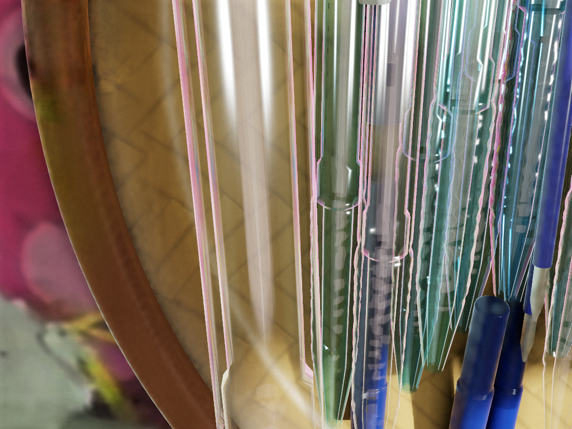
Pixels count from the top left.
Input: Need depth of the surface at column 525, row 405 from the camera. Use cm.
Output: ~14.9 cm
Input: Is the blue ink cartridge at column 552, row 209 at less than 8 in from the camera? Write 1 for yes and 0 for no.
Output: 1
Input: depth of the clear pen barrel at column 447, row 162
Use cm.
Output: ~11.0 cm
